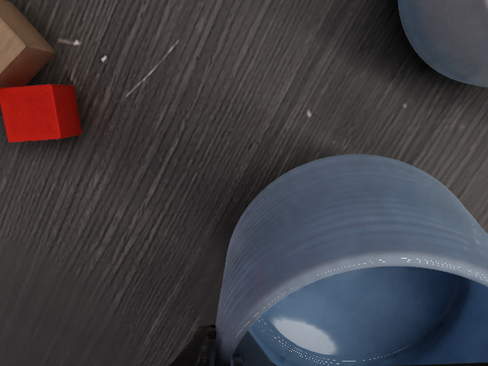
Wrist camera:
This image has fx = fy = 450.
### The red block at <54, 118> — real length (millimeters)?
about 34 mm

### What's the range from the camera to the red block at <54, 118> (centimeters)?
about 19.9 cm

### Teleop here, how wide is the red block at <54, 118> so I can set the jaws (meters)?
about 0.024 m

